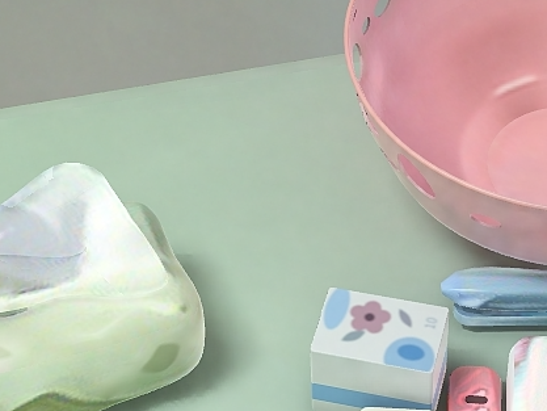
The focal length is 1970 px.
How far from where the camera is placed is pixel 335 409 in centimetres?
103.9

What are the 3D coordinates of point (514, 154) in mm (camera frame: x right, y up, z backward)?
(141, 30, -1158)

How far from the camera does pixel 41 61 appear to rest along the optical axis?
5.941ft

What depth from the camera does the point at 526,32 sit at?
1.194 m

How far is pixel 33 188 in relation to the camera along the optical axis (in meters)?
1.021

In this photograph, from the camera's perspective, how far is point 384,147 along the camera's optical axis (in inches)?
41.40

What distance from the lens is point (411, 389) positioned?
1.009 meters

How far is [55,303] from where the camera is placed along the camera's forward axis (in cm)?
101.6

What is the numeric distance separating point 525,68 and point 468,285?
0.183 m

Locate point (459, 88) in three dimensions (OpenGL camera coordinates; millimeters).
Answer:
(111, 69, -1174)

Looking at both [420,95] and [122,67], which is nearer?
[420,95]

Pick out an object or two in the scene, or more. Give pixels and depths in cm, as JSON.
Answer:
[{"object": "pink perforated bowl", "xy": [529, 54], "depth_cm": 119.1}, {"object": "blue stapler", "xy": [480, 285], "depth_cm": 106.3}, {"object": "white flower-patterned box", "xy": [396, 373], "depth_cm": 100.2}]

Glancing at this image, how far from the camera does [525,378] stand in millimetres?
1011

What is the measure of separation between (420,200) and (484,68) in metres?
0.146

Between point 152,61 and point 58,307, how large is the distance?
2.664 feet

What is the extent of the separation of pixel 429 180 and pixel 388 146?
32 mm
